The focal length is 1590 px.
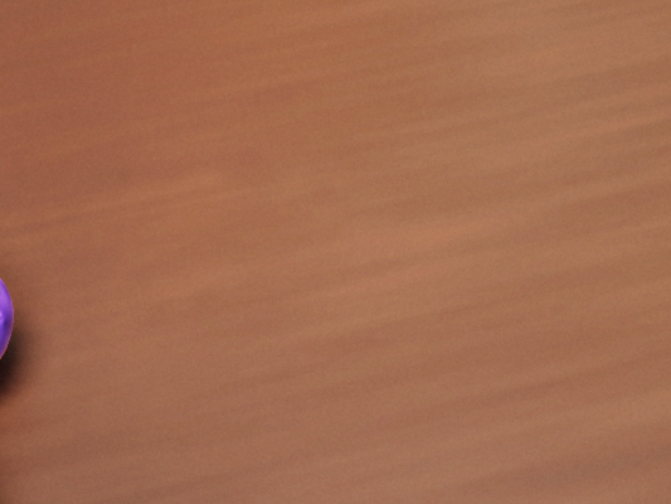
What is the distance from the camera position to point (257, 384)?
0.29 m

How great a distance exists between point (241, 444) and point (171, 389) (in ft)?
0.06

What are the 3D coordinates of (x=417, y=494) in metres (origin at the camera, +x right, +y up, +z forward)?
(0.014, -0.042, 0.279)

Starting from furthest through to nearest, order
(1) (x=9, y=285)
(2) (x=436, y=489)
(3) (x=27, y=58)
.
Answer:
(3) (x=27, y=58)
(1) (x=9, y=285)
(2) (x=436, y=489)

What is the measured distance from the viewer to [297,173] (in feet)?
1.05

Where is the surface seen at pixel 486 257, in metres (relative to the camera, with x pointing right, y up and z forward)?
(0.029, -0.001, 0.309)

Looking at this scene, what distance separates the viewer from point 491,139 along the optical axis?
0.33 metres

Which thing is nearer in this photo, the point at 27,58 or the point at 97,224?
the point at 97,224

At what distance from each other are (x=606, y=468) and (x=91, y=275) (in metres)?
0.10

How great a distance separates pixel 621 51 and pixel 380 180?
6.4 cm

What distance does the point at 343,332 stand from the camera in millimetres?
298

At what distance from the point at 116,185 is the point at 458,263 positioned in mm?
70

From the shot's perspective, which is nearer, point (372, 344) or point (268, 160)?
point (372, 344)

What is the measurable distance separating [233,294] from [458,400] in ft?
0.16

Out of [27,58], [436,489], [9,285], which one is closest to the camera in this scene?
[436,489]

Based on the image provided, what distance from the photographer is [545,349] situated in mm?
297

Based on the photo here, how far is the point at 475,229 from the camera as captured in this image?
31.3cm

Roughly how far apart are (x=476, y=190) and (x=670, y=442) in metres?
0.07

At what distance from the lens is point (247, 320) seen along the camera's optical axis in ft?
0.98

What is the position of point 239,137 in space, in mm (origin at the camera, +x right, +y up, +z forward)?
(-20, 23, 324)

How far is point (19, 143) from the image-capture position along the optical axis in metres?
0.32

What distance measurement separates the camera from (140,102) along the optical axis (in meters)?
0.33

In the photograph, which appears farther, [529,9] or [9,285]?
[529,9]
